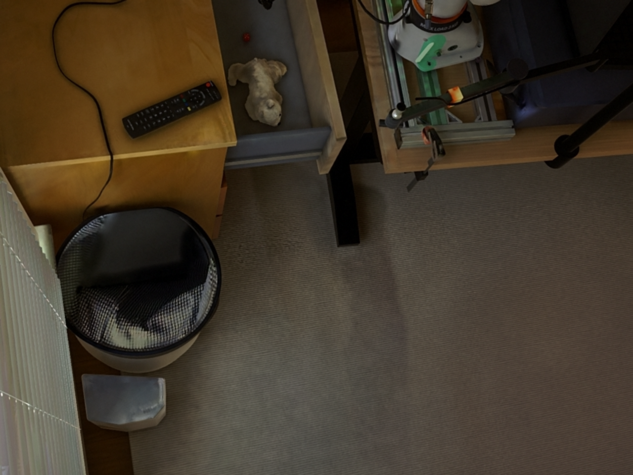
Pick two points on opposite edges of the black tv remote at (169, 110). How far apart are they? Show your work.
True span: about 21.3 cm
Edges: (125, 130), (218, 90)
Span in pixels = sqrt((218 - 125)^2 + (130 - 90)^2) = 101 px
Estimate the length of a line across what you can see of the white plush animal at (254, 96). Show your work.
True span: about 14.5 cm
Edges: (252, 118), (258, 58)
Span in pixels = sqrt((258 - 252)^2 + (118 - 58)^2) = 60 px
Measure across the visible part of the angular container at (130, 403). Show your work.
True span: about 19.0 cm
Edges: (84, 401), (165, 405)
Span in pixels = sqrt((165 - 84)^2 + (405 - 401)^2) = 81 px
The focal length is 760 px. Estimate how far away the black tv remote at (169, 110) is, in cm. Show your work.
Depth = focal length * true span / span in pixels = 760 * 21.3 / 101 = 160.3 cm
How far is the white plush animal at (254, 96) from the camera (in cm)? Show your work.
Depth = focal length * true span / span in pixels = 760 * 14.5 / 60 = 183.7 cm
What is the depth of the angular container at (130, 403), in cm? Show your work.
Depth = focal length * true span / span in pixels = 760 * 19.0 / 81 = 178.3 cm
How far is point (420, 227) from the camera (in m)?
2.482
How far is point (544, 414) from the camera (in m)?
2.372
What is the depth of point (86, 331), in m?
1.783
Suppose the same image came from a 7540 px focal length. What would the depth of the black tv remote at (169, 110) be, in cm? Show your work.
Depth = focal length * true span / span in pixels = 7540 * 21.3 / 101 = 1590.1 cm
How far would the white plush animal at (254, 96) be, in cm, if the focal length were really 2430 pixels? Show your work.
Depth = focal length * true span / span in pixels = 2430 * 14.5 / 60 = 587.2 cm
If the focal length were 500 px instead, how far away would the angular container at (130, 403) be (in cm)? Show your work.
Depth = focal length * true span / span in pixels = 500 * 19.0 / 81 = 117.3 cm
